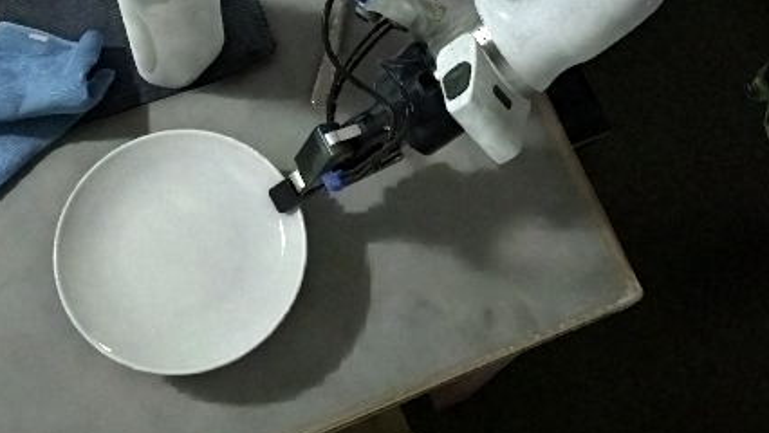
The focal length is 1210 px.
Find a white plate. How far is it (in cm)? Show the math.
Position in the image: (188, 230)
Opposite edges: (54, 252), (306, 252)
Span in the image = 306 - 54 = 252 px
True span ~ 19.6 cm
Distance = focal length * true span / span in the image = 1210 * 19.6 / 252 = 94.1 cm
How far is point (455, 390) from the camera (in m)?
1.53
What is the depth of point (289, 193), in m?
0.96
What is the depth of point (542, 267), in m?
1.03
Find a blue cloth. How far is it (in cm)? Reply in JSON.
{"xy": [11, 85], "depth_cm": 99.1}
